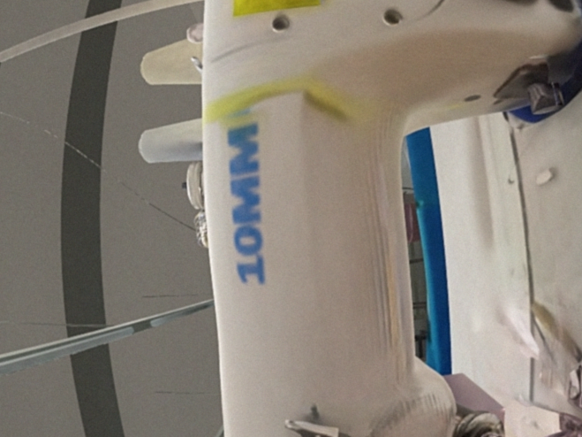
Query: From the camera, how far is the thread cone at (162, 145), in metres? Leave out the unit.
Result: 0.486
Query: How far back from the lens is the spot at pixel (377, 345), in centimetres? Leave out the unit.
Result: 14.6
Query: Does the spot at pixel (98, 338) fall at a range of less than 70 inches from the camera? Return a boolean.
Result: true
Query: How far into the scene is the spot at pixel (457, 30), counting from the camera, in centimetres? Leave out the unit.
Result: 15.5
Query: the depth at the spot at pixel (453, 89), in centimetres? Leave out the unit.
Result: 18.0
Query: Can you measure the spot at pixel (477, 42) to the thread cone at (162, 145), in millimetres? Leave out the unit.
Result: 419
